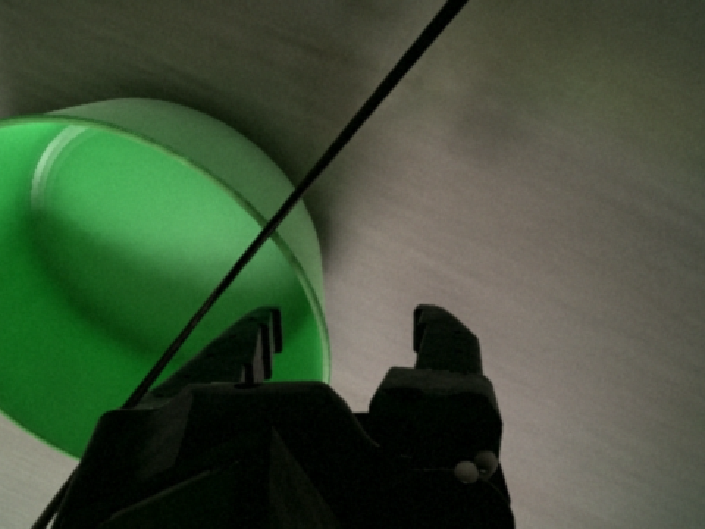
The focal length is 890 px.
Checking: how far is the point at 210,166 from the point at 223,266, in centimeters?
6.3 cm

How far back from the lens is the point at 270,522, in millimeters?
90 mm

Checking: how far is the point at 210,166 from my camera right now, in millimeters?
193 mm

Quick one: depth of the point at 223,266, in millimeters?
251 mm

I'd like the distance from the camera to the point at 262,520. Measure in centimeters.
8.9 cm

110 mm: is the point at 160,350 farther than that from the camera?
Yes

